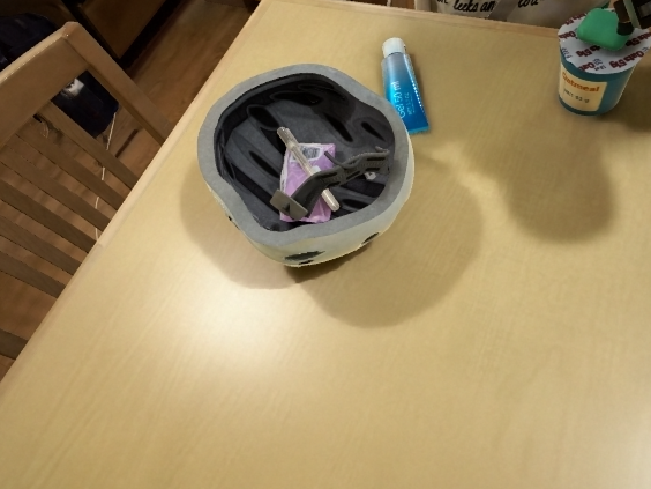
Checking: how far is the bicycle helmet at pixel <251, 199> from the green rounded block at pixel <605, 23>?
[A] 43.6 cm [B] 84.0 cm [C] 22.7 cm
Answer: [A] 43.6 cm
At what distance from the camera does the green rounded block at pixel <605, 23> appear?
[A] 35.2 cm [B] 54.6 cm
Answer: [B] 54.6 cm
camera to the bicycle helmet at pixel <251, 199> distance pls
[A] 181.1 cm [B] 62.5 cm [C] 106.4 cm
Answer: [B] 62.5 cm
